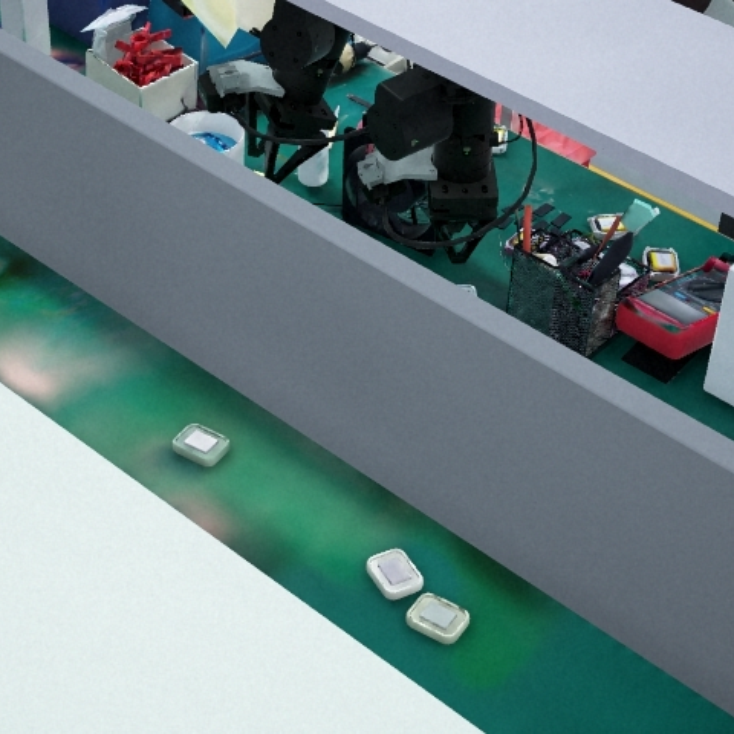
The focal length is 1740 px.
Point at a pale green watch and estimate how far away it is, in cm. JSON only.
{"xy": [190, 438], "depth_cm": 162.6}
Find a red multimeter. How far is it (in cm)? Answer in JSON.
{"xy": [667, 320], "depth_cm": 169.7}
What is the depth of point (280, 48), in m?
1.715
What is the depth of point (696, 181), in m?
1.249
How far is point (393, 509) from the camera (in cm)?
157.9
